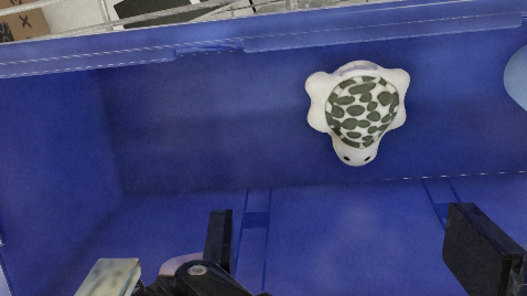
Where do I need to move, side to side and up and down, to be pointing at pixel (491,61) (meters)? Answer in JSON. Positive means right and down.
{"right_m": 0.114, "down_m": -0.038}

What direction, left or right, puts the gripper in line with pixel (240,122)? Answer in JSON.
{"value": "left"}

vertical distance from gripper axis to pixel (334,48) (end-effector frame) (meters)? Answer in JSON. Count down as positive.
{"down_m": -0.045}

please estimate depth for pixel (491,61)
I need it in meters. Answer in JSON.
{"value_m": 0.290}

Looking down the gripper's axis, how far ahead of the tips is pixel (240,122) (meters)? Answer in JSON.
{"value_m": 0.160}

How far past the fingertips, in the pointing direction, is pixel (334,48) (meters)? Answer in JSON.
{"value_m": 0.153}

